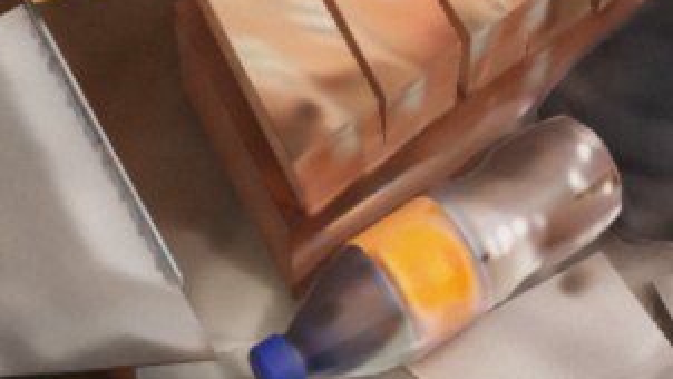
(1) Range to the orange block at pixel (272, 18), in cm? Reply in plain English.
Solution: Somewhere near 75.0 cm.
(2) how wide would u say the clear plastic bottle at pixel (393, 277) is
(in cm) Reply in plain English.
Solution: Maybe 5.6 cm.
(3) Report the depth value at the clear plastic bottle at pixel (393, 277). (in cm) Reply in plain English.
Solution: About 78.4 cm.
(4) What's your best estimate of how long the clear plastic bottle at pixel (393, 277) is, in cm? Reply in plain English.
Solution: I'd put the clear plastic bottle at pixel (393, 277) at 16.0 cm.
